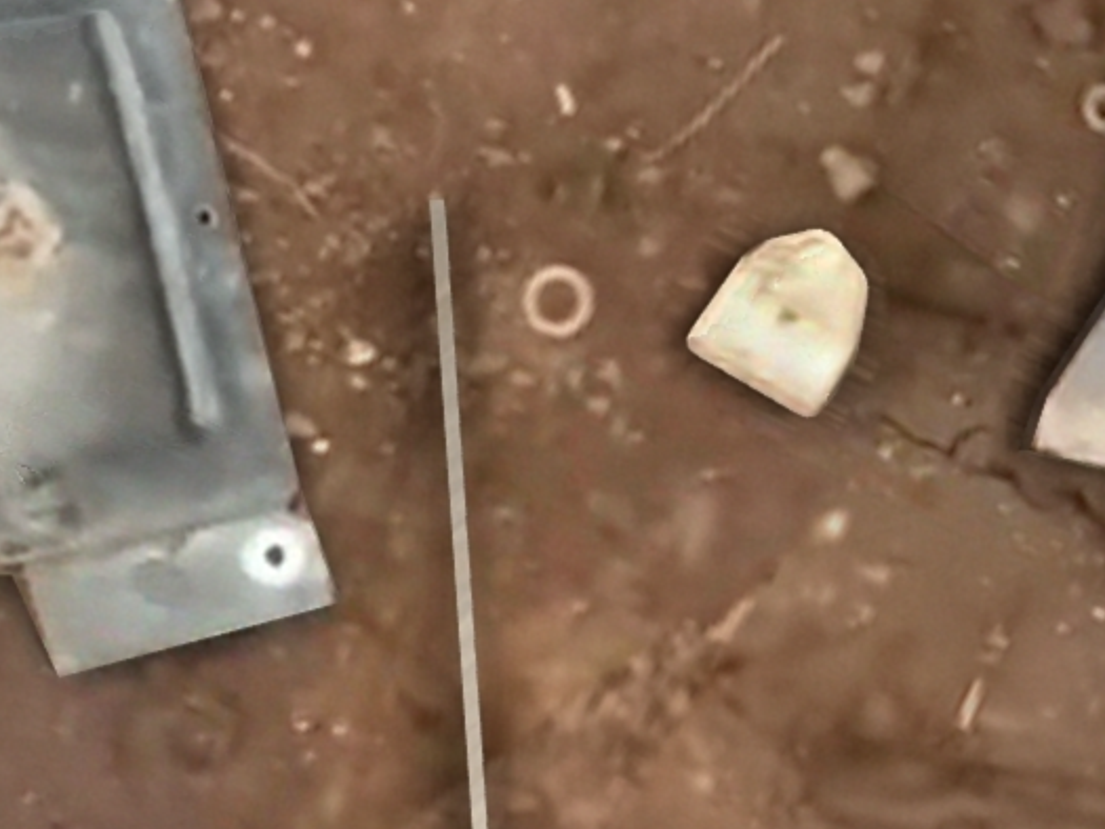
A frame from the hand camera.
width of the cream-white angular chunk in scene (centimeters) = 3.3
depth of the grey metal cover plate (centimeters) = 26.9
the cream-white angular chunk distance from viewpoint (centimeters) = 26.2
